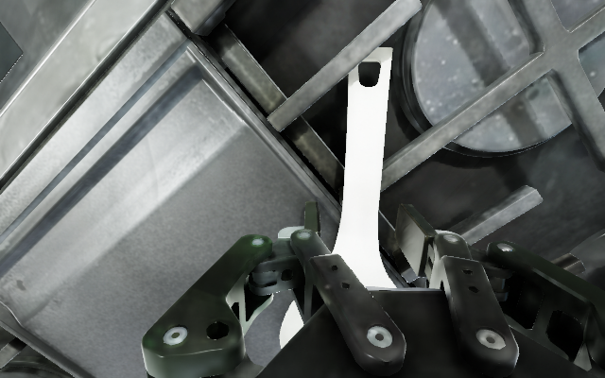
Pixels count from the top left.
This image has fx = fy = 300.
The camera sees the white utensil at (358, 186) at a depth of sixteen centimetres.
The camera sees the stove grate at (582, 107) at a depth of fourteen centimetres.
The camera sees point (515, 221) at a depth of twenty-two centimetres.
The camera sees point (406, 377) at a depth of seven centimetres.
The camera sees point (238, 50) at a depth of sixteen centimetres.
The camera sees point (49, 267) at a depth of twenty centimetres.
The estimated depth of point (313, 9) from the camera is eighteen centimetres.
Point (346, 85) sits nineteen centimetres from the camera.
